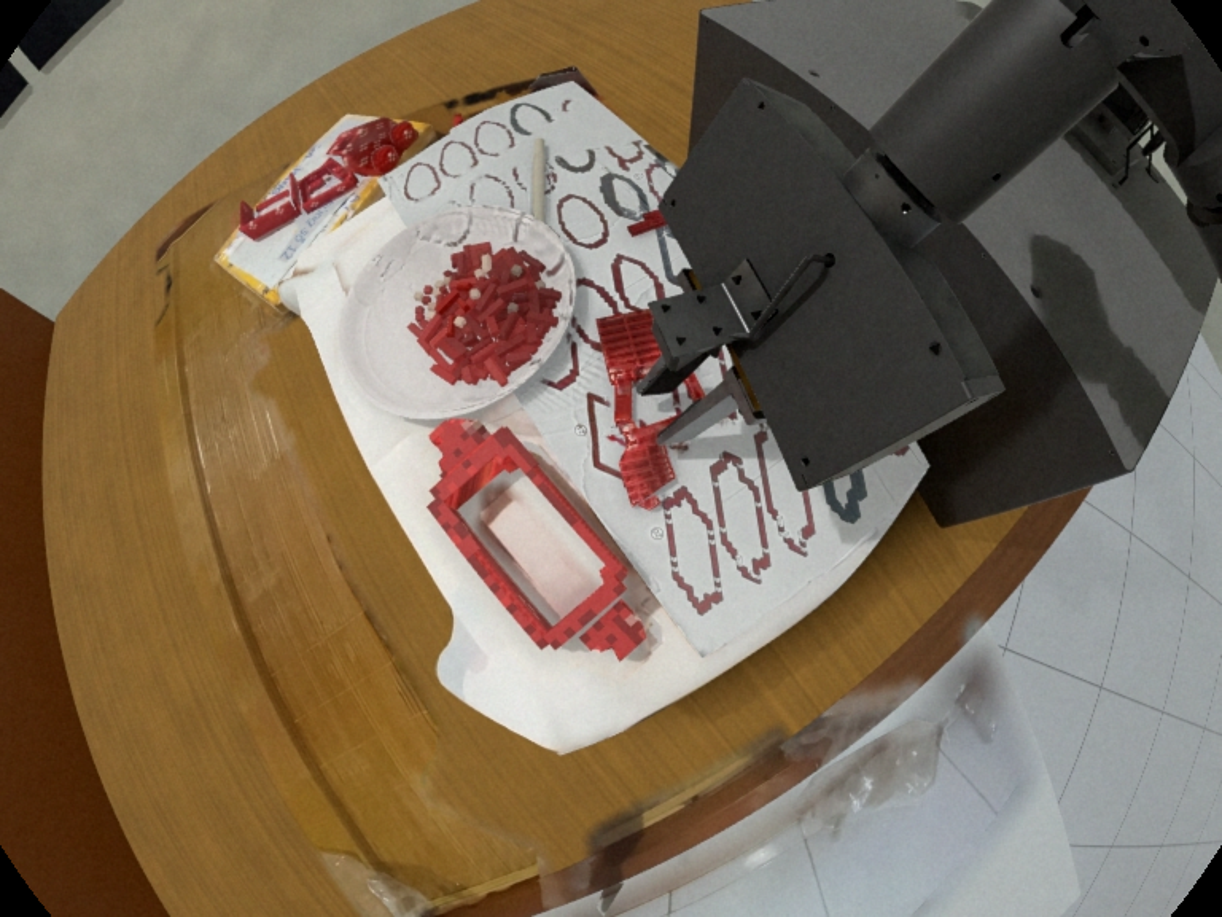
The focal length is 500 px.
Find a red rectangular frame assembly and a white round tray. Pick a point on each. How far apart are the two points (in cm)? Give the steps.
Red rectangular frame assembly: pixel (465, 452), depth ~ 28.9 cm
White round tray: pixel (390, 378), depth ~ 32.6 cm
Offset in the image plane ~ 8.7 cm
Depth offset = 32.6 - 28.9 = 3.7 cm
Distance = sqrt(offset in the image plane**2 + depth offset**2) = sqrt(8.7**2 + 3.7**2) = 9.5 cm
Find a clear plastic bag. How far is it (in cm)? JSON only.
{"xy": [899, 772], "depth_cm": 70.5}
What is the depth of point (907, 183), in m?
0.130
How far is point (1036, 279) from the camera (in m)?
0.248
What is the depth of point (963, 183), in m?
0.111
